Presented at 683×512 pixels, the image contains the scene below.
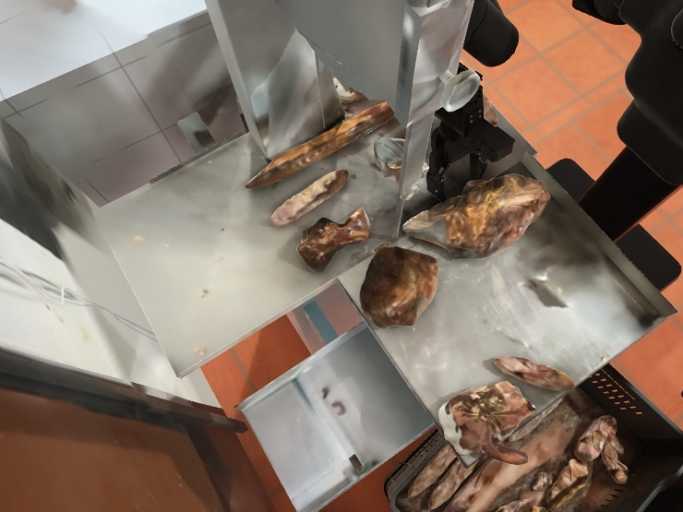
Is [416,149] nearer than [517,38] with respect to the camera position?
Yes

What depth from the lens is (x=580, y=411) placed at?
1.322m

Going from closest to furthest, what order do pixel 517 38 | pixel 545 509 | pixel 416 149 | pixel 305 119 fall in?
pixel 416 149, pixel 517 38, pixel 305 119, pixel 545 509

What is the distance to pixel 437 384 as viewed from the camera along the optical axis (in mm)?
902

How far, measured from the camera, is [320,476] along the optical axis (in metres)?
0.954

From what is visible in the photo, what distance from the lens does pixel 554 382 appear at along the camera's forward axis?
870 millimetres

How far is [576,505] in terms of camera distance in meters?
1.246

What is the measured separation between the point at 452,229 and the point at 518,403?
32.9 cm

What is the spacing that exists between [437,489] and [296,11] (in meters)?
1.100

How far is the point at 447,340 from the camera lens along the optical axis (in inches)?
36.62

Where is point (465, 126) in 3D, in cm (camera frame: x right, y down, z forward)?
(21.0, -21.8, 85.1)

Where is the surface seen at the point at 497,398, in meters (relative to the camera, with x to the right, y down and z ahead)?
(0.269, 0.245, 0.864)

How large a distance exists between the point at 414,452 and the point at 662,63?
4.016 feet

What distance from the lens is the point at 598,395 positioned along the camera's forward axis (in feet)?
4.333

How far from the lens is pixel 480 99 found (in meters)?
0.827

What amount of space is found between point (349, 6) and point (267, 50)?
0.314 m
